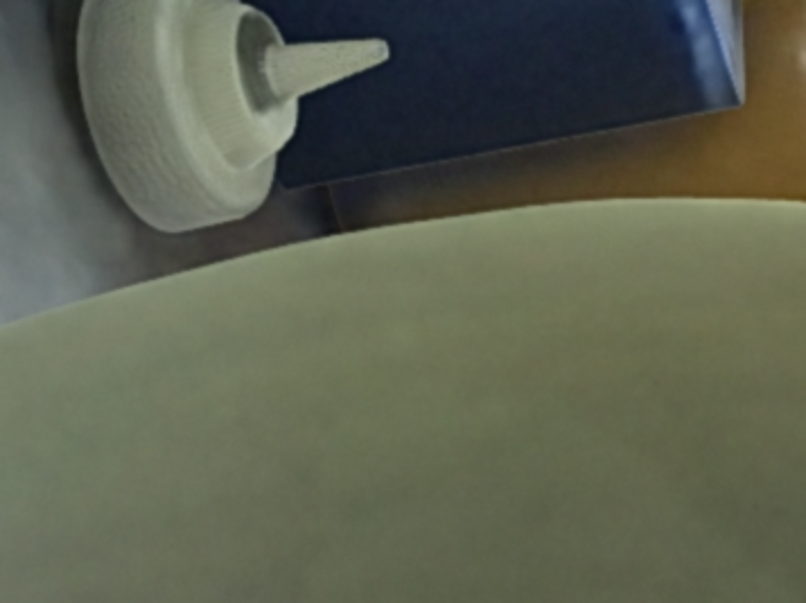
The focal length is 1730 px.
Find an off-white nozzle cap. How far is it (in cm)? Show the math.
Position in the image: (217, 71)
Edge pixels: (147, 223), (246, 4)
Size in pixels = sqrt((246 - 147)^2 + (223 - 4)^2) = 240 px
True size: about 4.8 cm
Distance from the camera = focal length * true size / size in pixels = 1730 * 4.8 / 240 = 34.6 cm
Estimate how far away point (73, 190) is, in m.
0.322
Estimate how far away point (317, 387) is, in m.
0.178
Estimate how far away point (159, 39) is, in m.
0.331
